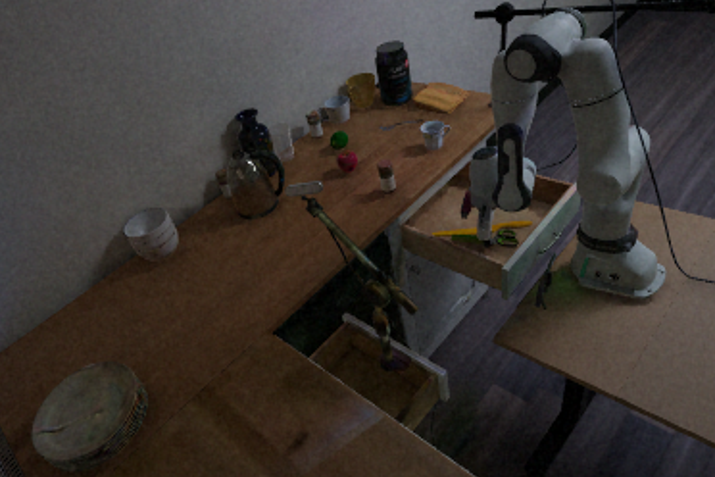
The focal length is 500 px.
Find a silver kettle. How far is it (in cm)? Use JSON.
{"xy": [256, 185], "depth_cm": 167.2}
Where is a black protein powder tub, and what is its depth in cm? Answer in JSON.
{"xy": [391, 70], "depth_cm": 200.1}
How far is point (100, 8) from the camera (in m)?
1.410
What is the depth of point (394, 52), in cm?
196.6
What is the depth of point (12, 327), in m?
1.547
